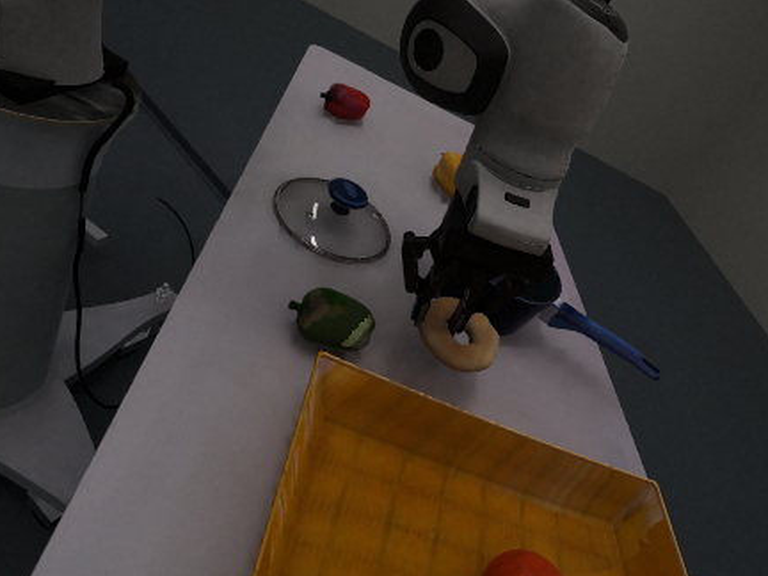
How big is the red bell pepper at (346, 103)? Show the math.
Physical span ≈ 8.3 cm
Edges: (323, 92), (365, 113)
Span in pixels = √((365 - 323)² + (113 - 92)²) = 47 px
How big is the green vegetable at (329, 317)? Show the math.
Physical span ≈ 8.9 cm
Edges: (288, 307), (373, 329)
Span in pixels = √((373 - 288)² + (329 - 307)²) = 88 px
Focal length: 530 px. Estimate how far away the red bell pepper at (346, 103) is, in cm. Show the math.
Depth = focal length · physical span / span in pixels = 530 · 8.3 / 47 = 93.6 cm
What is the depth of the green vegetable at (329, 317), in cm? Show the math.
Depth = focal length · physical span / span in pixels = 530 · 8.9 / 88 = 53.6 cm
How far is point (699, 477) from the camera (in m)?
2.00
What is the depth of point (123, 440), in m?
0.40
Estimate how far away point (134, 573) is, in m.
0.34
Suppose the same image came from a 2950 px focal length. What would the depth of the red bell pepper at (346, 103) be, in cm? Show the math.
Depth = focal length · physical span / span in pixels = 2950 · 8.3 / 47 = 521.0 cm
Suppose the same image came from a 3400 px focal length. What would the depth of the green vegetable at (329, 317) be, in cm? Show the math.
Depth = focal length · physical span / span in pixels = 3400 · 8.9 / 88 = 343.9 cm
